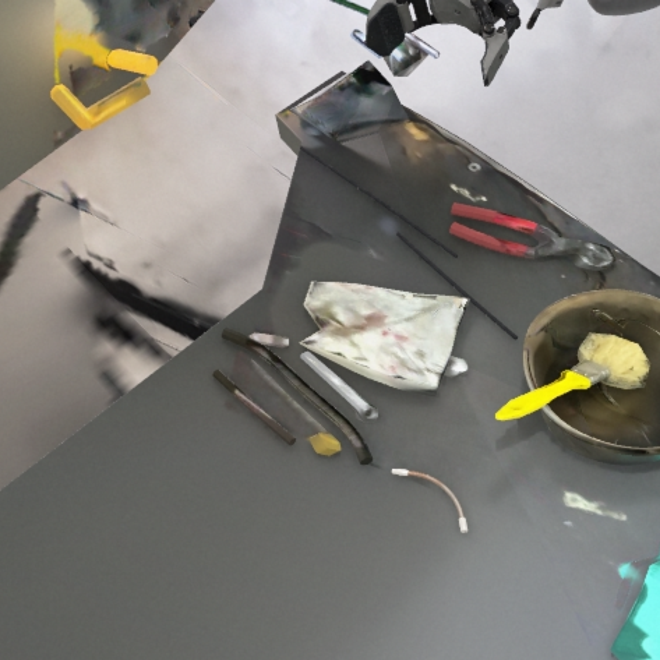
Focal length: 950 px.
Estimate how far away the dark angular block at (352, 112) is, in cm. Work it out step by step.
Actual size ≈ 10.8 cm
Edges: (322, 132), (393, 87)
Apparent size = sqrt((393 - 322)^2 + (132 - 87)^2) = 84 px
Distance = focal length * actual size / apparent size = 950 * 10.8 / 84 = 122.1 cm
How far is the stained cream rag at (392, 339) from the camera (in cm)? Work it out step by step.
Actual size ≈ 14.1 cm
Edges: (321, 330), (452, 347)
Apparent size = sqrt((452 - 321)^2 + (347 - 330)^2) = 132 px
Distance = focal length * actual size / apparent size = 950 * 14.1 / 132 = 101.5 cm
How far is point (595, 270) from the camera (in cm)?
104.1
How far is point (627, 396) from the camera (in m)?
0.940
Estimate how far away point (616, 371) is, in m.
0.923
